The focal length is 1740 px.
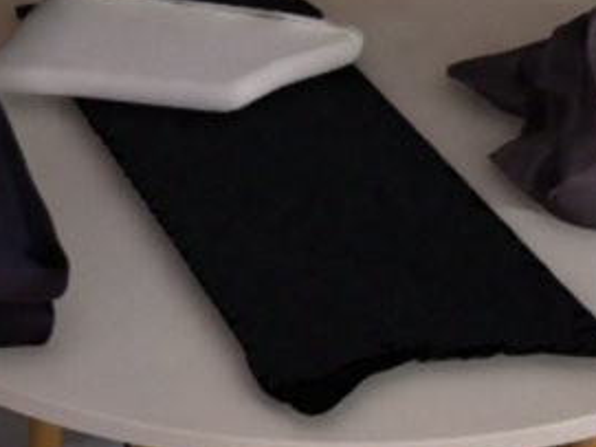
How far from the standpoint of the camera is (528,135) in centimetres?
131.0

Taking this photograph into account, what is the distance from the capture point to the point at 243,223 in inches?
47.29

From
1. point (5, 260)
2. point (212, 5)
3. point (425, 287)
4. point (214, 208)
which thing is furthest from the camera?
point (212, 5)

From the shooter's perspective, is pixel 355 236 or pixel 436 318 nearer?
pixel 436 318

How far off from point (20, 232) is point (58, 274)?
0.048 meters

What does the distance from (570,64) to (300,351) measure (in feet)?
1.166

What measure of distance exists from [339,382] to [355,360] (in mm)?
25

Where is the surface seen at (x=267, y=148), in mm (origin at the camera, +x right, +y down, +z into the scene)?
(-23, -55, 1293)

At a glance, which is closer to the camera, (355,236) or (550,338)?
(550,338)

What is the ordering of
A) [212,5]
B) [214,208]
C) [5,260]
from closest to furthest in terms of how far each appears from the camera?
1. [5,260]
2. [214,208]
3. [212,5]

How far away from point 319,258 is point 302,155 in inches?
5.58

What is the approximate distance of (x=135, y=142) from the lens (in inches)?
51.10

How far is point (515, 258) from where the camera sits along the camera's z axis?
1173 mm

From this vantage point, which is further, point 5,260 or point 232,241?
point 232,241

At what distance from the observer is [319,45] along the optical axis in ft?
4.559

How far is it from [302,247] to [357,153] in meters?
0.139

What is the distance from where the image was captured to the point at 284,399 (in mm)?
1034

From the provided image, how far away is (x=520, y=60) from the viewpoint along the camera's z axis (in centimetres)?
137.1

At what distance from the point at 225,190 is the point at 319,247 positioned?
0.099 metres

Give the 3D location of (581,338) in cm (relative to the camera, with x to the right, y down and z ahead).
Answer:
(17.4, 7.1, 109.5)

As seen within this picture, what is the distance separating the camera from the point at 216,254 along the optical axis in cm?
116.7

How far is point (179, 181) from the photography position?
1.249m

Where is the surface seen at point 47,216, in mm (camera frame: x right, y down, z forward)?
(-158, -4, 1097)
